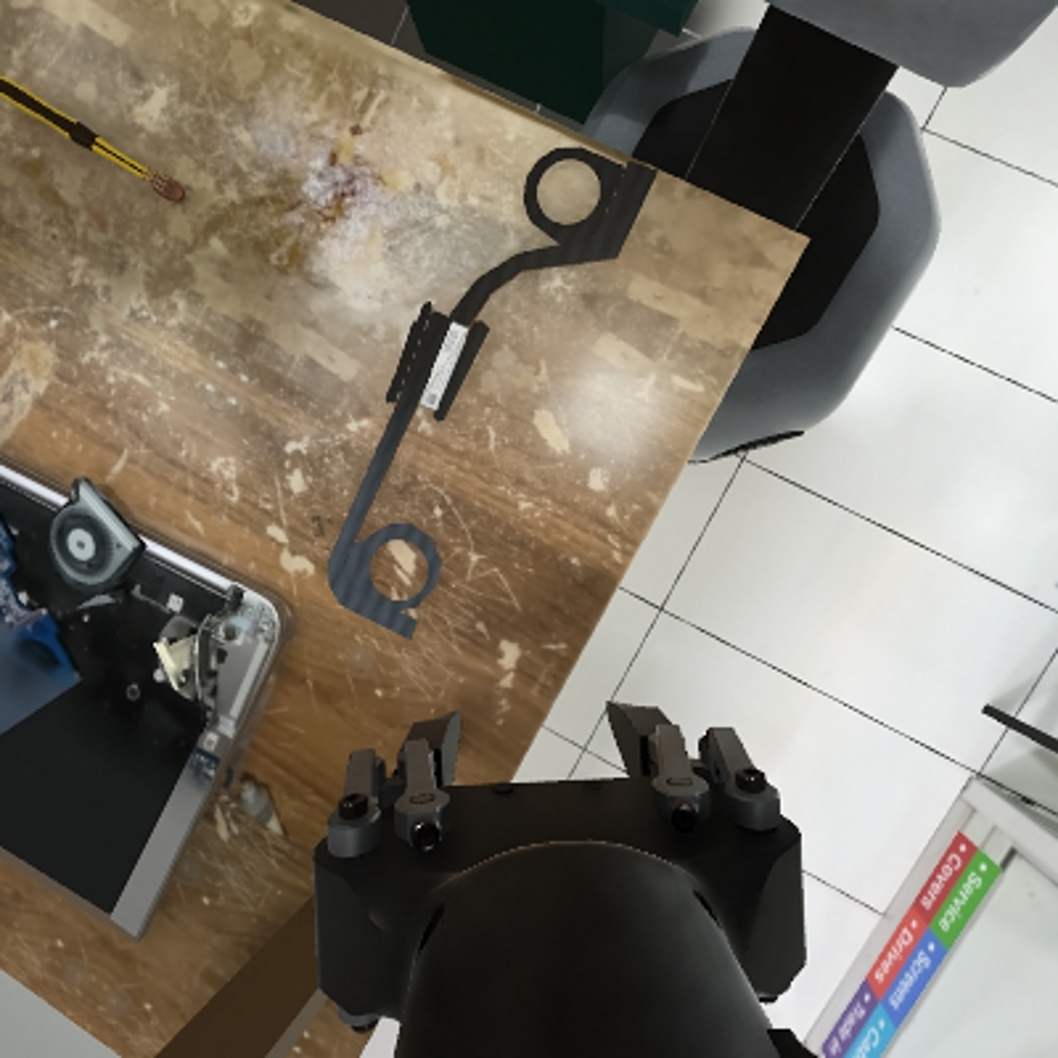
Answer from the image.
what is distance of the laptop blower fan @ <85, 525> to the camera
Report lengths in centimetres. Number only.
32.4
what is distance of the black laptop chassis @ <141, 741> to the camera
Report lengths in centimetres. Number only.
33.7
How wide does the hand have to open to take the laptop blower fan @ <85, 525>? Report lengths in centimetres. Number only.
5.4
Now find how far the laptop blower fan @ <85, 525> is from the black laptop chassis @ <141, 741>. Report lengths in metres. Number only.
0.128
